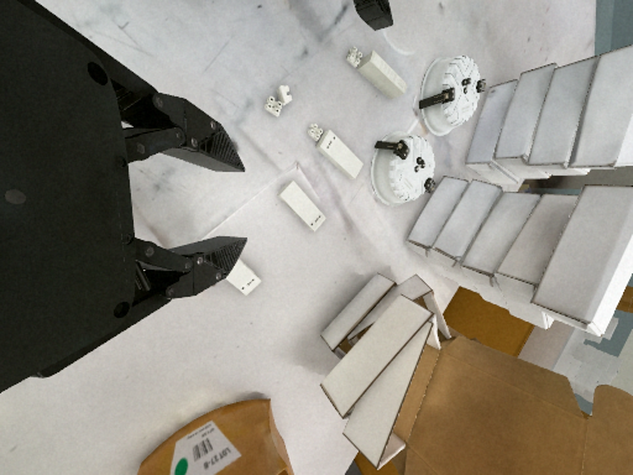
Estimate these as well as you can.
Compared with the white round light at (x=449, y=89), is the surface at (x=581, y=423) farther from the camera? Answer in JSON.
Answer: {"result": false}
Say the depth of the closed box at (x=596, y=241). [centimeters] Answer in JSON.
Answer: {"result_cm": 30.4}
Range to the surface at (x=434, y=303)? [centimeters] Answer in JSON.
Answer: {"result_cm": 43.5}
